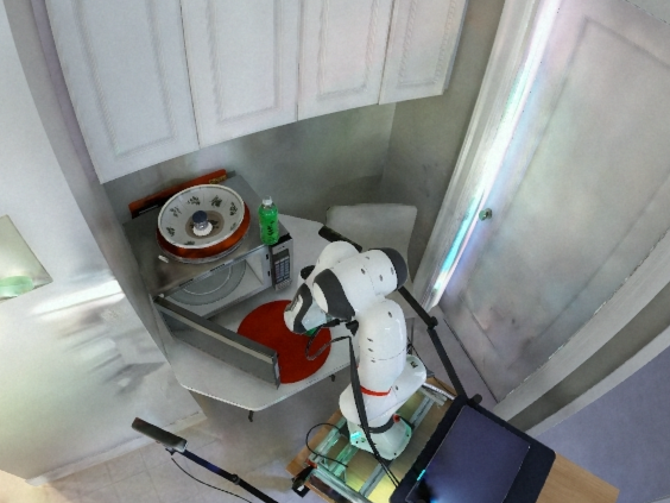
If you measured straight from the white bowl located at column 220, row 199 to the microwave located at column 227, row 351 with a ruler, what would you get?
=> Roughly 602mm in a straight line.
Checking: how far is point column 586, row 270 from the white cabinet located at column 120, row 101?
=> Approximately 1699mm.
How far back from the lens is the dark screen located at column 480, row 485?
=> 958mm or so.
